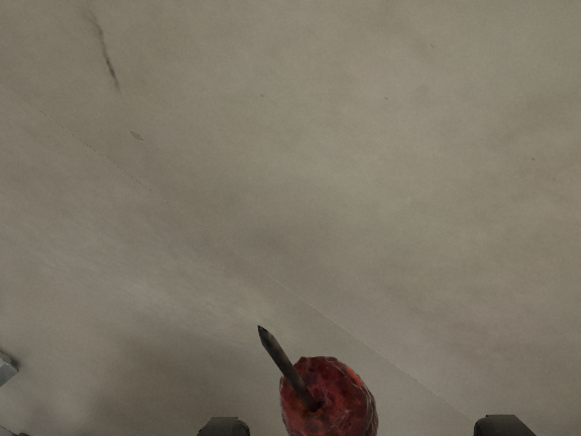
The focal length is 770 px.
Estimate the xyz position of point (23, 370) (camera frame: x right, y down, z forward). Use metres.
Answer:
(-0.366, 0.209, 1.067)

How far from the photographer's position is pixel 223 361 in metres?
0.613

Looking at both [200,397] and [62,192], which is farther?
[200,397]

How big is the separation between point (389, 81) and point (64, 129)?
0.209 metres

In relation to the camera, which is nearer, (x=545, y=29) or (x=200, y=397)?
(x=545, y=29)

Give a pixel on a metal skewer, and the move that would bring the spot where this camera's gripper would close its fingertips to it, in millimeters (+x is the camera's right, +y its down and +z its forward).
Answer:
(303, 394), offset (-7, 1, 62)

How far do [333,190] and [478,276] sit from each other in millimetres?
74

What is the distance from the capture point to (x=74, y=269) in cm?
59.3

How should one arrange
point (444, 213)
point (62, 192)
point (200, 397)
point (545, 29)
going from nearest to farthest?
1. point (545, 29)
2. point (444, 213)
3. point (62, 192)
4. point (200, 397)

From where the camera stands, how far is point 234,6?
0.267 meters

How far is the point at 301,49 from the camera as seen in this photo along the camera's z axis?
0.270 m

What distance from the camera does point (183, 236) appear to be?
448 millimetres

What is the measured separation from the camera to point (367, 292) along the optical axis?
1.308 ft

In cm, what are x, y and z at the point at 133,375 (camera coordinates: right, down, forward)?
(-16.0, 16.2, 79.3)

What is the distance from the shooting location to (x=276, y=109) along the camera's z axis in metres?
0.305

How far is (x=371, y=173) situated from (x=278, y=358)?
17.0 centimetres

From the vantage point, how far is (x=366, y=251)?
365 mm

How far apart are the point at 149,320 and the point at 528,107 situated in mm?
429
